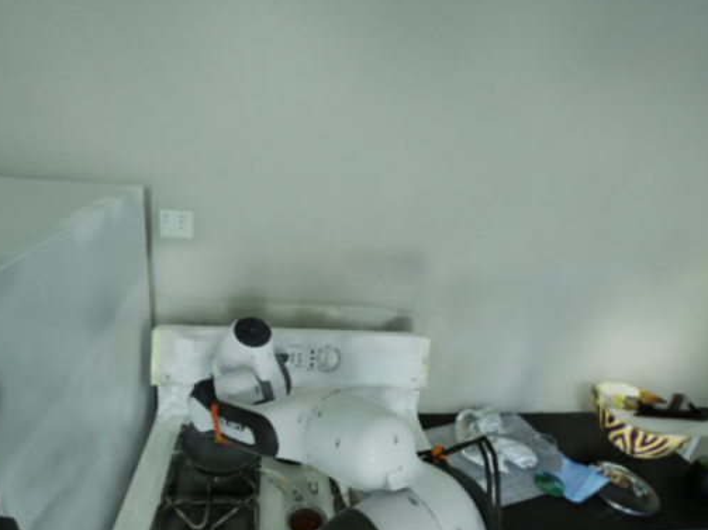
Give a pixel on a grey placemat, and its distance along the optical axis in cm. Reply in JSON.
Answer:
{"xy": [521, 489], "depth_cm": 129.3}

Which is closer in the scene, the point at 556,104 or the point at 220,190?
the point at 220,190

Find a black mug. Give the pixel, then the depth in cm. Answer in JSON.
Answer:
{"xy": [704, 485], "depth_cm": 135.8}

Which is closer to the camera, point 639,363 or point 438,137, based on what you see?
point 438,137

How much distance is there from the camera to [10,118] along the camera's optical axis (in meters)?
0.987

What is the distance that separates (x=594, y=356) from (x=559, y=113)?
0.915 metres

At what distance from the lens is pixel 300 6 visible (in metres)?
1.046

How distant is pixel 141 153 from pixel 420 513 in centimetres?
106.7

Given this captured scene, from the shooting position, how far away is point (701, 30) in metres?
1.285

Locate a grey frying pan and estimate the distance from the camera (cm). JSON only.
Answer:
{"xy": [218, 459], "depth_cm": 96.5}

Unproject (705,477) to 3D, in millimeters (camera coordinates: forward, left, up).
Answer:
(1356, -1054, -647)

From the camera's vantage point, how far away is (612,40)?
124.1cm

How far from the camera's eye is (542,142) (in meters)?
1.305

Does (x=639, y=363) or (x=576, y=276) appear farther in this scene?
(x=639, y=363)

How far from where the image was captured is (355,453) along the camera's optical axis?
0.458 m

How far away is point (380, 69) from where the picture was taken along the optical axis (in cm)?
113.7

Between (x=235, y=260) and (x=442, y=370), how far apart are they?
83.4 centimetres

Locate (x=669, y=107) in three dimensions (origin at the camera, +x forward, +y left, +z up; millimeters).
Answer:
(1349, -927, 467)

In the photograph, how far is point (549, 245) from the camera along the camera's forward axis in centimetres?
143.5

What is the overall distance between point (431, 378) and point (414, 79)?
0.995m
